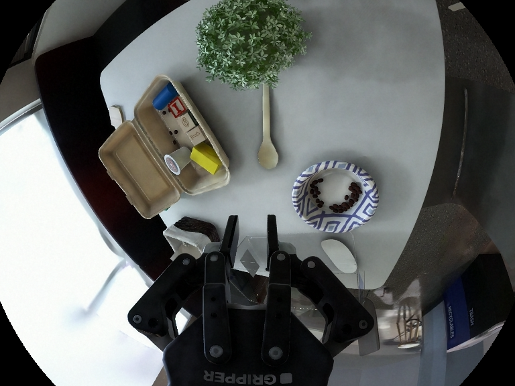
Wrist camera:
Operator: Check the distance from my fingertips to the small cup. Measure in cm. Answer in JSON.
Robot: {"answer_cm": 27.6}
Operator: Relative to the gripper, how far over to the left or right is the lined basket seen at (189, 234), in cm? Answer in JSON. Count right as positive.
Robot: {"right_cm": -17.9}
Operator: Teleop check — nudging the hand 40 centimeters forward, would it still be short of the lined basket seen at (189, 234)? Answer in JSON.
Robot: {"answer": false}
Operator: Determine how far the end effector tips are from the spoon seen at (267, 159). Measure in cm. Answer in JSON.
Robot: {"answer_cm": 20.3}
Operator: how far the green plant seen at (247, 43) from gripper fingers
Measure in cm. Answer in JSON.
Robot: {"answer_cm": 16.5}
Operator: Which way is the patterned bowl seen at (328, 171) from the fingertips, left or right, and how far, in cm? Answer in JSON. Positive means right.
Robot: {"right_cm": 12.5}
